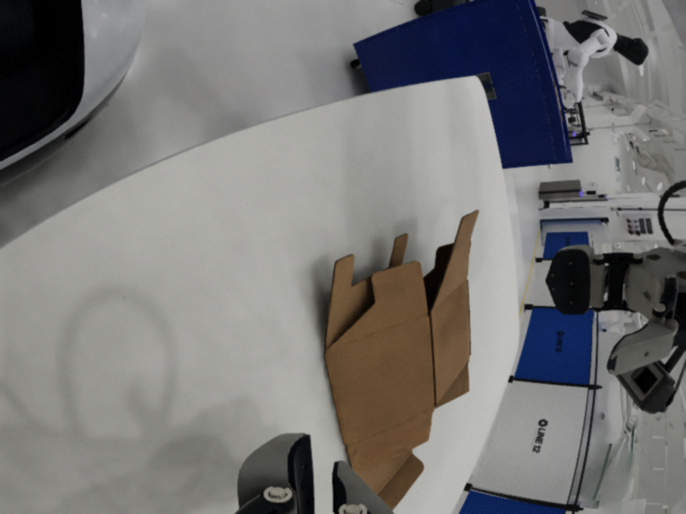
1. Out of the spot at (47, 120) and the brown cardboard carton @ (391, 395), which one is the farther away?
The spot at (47, 120)
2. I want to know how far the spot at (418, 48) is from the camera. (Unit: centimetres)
109.9 cm
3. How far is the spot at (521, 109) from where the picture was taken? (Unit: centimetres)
101.6 cm
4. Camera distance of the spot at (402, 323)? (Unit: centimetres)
20.9 cm
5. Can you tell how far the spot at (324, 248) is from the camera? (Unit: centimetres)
19.4 cm
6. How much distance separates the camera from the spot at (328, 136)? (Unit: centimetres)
19.6 cm
